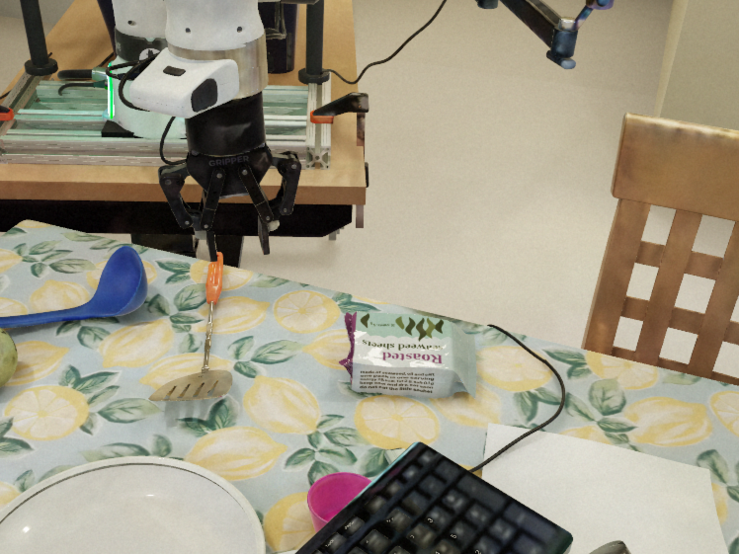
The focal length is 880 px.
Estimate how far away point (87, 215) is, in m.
1.291
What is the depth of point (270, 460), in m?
0.779
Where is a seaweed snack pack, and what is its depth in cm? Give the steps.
Position in the image: (430, 366)
Endpoints: (349, 350), (476, 360)
Span in pixels = √((476 - 349)² + (360 - 350)²) = 127 px
Physical span ≈ 12.7 cm
Distance from the camera = focal length · physical span / span in pixels = 880 · 12.7 / 127 = 88.0 cm
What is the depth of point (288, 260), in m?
2.511
